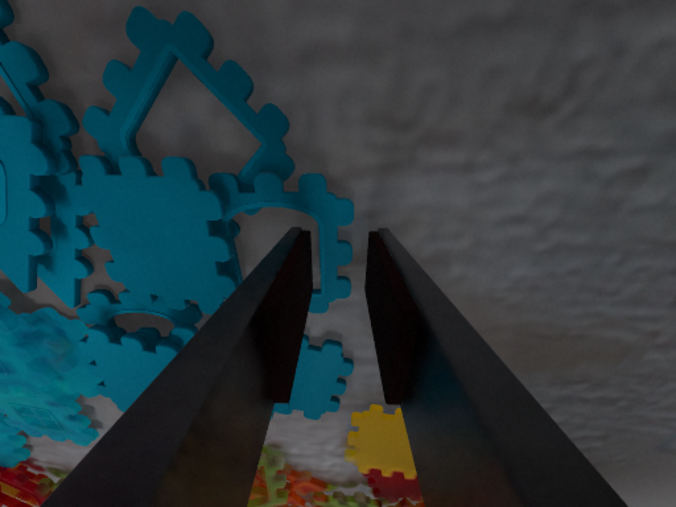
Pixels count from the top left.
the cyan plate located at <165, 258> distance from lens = 76 millimetres
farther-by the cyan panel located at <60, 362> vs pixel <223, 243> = 34 millimetres
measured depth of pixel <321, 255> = 78 millimetres
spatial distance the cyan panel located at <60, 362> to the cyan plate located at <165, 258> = 92 millimetres
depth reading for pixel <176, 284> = 80 millimetres
